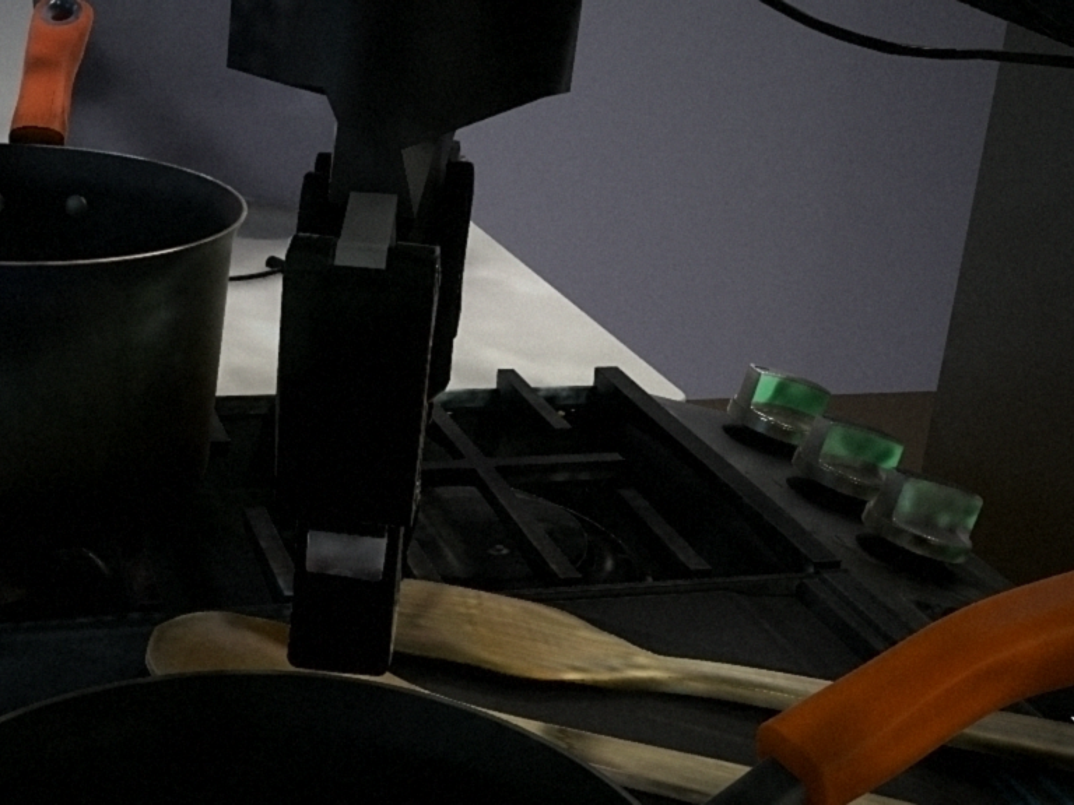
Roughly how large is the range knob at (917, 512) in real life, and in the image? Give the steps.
True size ≈ 5.1 cm
Endpoints: (875, 498), (971, 530)
Size in pixels = √((971 − 875)² + (530 − 498)²) = 101 px
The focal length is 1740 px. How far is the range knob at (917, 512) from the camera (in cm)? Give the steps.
Distance = focal length × true size / size in pixels = 1740 × 5.1 / 101 = 87.9 cm
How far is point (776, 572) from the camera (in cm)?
79.9
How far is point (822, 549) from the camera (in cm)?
77.1
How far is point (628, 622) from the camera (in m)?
0.702
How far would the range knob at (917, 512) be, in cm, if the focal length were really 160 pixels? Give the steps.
Distance = focal length × true size / size in pixels = 160 × 5.1 / 101 = 8.1 cm
